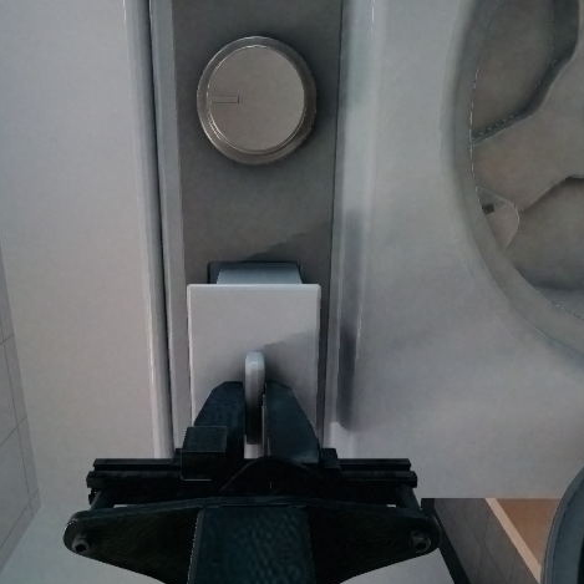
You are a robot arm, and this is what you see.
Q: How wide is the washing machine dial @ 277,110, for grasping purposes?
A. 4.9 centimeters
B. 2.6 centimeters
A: A.
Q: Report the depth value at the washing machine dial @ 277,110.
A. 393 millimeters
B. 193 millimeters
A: B.
